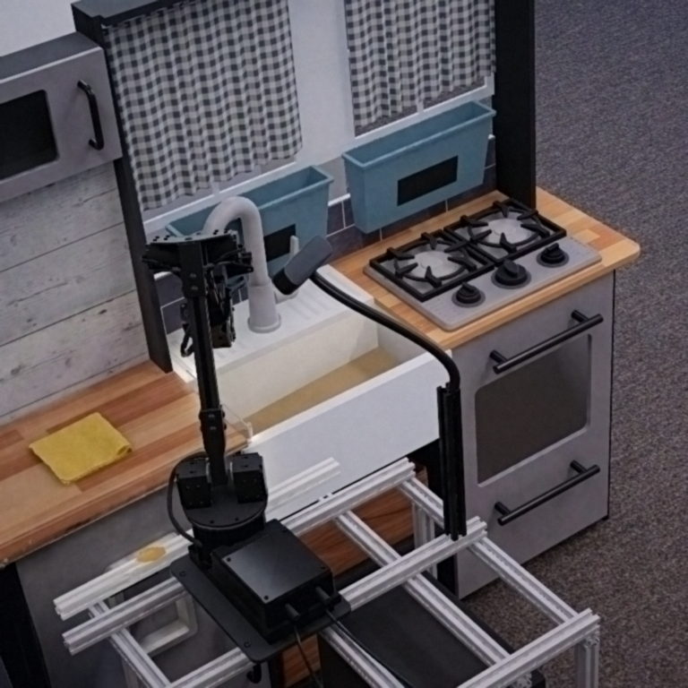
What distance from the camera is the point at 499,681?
5.469 feet

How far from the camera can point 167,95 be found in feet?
6.705

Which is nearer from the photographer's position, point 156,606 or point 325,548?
point 156,606

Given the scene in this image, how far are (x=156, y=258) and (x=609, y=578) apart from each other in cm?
110.8

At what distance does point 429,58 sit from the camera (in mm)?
2274

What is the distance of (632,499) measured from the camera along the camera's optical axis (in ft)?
8.723

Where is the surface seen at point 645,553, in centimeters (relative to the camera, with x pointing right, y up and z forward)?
(49.2, -34.1, 255.1)

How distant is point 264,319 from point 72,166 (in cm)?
40.5

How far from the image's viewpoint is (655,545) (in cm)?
256.4

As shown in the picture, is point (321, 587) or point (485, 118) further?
point (485, 118)

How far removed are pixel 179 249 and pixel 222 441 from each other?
22.0 cm

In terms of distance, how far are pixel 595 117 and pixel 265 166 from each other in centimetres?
111.1

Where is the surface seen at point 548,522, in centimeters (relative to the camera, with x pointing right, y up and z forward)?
(32.9, -28.7, 251.1)

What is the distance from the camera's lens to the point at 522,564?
2551 millimetres

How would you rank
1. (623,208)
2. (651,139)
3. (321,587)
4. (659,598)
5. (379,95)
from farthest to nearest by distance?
1. (651,139)
2. (623,208)
3. (659,598)
4. (379,95)
5. (321,587)

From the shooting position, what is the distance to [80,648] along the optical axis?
1770 millimetres

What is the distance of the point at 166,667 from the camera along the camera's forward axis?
2.162 meters
